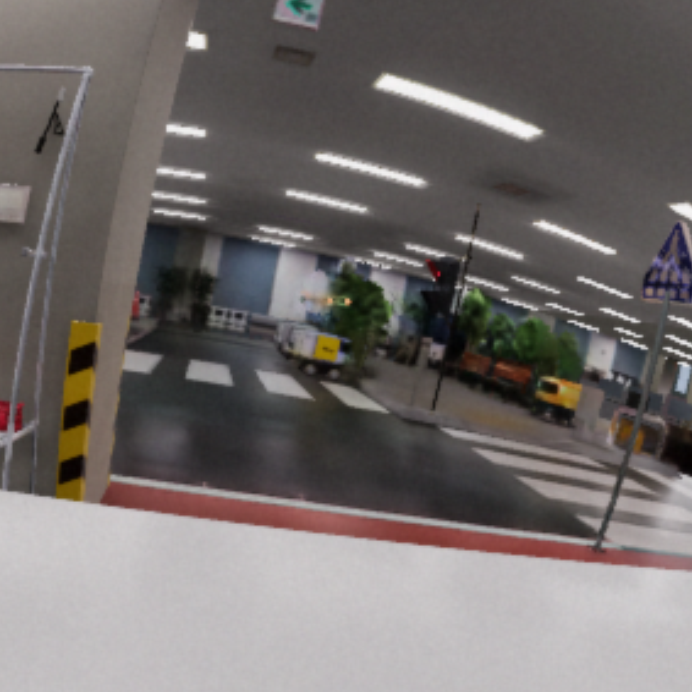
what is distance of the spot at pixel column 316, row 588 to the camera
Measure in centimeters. The depth is 30.6 centimeters.
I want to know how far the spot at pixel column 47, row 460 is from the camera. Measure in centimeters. Its depth is about 173.9 centimeters.
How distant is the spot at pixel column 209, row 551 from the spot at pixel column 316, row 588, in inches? It's about 2.7 inches.
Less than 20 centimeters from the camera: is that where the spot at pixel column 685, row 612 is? no
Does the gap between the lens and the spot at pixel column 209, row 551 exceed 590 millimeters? no
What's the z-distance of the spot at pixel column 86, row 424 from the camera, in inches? I'd estimate 69.3 inches.
